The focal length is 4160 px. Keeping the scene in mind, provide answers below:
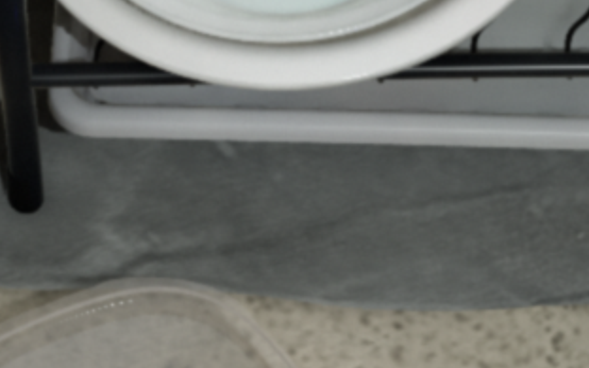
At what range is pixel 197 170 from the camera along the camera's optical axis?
1.696 meters

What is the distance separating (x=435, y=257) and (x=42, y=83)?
0.577 feet

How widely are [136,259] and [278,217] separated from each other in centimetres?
6.0

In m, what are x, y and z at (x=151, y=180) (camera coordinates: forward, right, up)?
(1.695, -0.058, 0.002)

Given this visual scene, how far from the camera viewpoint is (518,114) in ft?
5.432

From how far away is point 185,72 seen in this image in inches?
63.40

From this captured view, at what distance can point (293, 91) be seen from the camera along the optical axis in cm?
168.8

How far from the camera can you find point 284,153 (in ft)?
5.584

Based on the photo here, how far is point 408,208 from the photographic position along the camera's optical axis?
5.536 ft

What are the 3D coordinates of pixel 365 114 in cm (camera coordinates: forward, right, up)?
(165.4, 2.8, 2.8)

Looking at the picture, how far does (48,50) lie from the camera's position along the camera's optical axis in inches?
68.23

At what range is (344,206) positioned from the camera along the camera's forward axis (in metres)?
1.688

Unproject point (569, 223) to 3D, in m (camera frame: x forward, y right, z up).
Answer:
(1.680, 0.111, -0.016)

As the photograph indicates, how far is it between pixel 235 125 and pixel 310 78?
6.0 cm

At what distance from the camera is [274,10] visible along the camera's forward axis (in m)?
1.659
